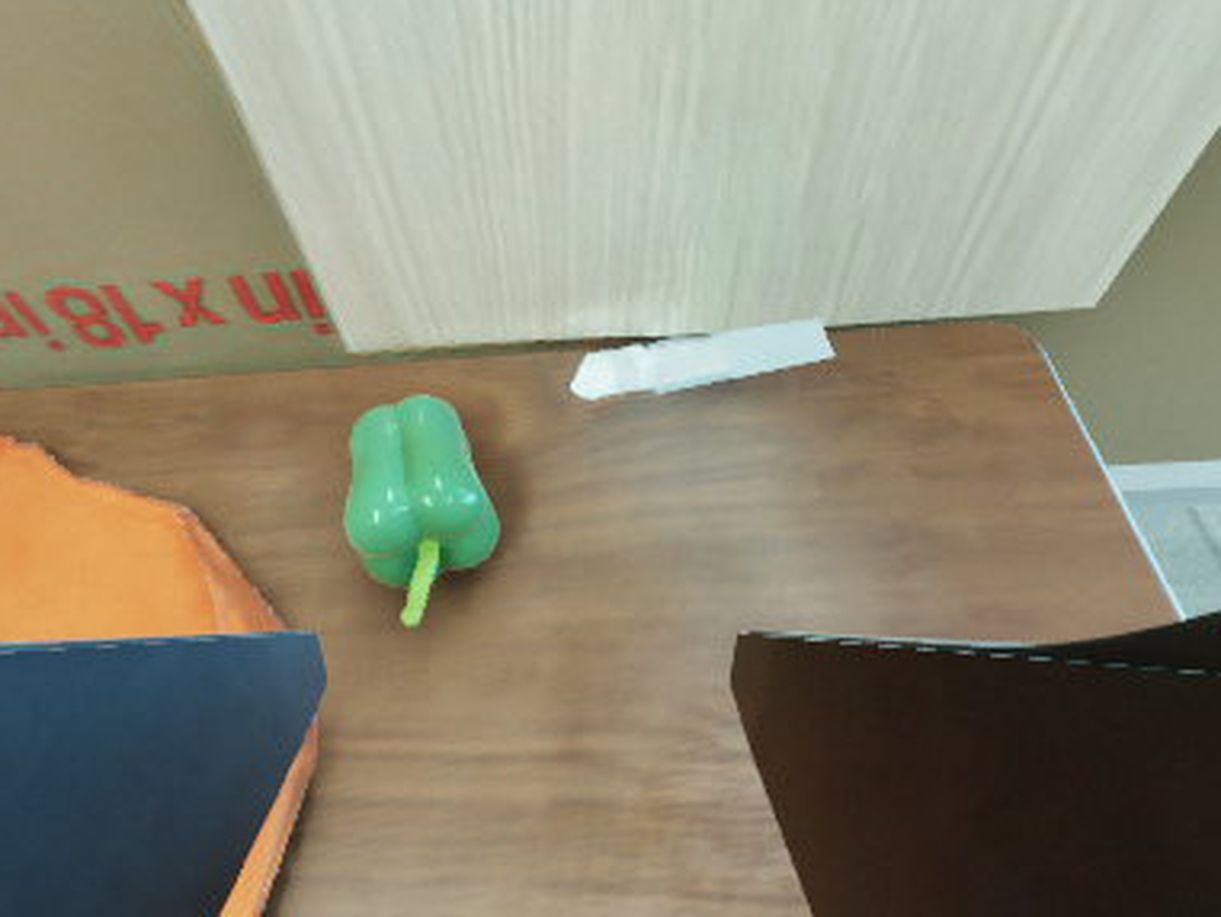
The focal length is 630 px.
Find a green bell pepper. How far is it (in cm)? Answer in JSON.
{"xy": [415, 537], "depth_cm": 19.0}
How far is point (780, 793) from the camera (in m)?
0.09
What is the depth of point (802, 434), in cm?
23.1
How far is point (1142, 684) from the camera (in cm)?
3.5
